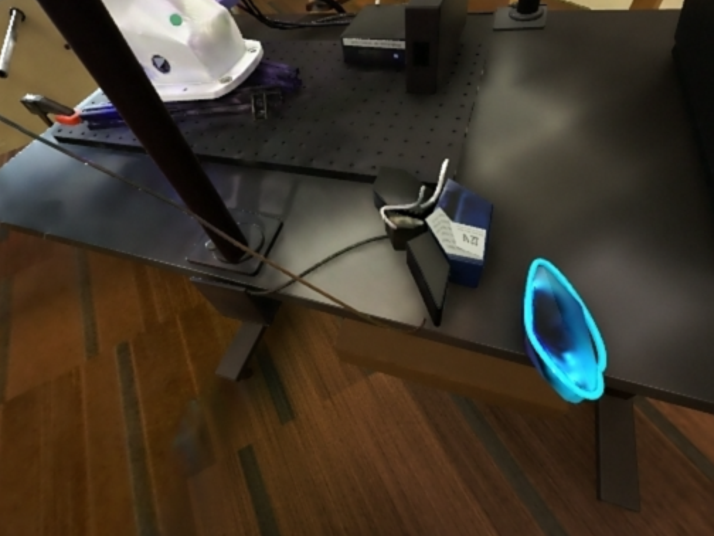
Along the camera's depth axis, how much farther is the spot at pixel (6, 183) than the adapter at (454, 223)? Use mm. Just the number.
197

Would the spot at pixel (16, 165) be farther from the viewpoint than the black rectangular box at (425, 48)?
yes

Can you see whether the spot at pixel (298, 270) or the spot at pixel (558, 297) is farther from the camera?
spot at pixel (298, 270)

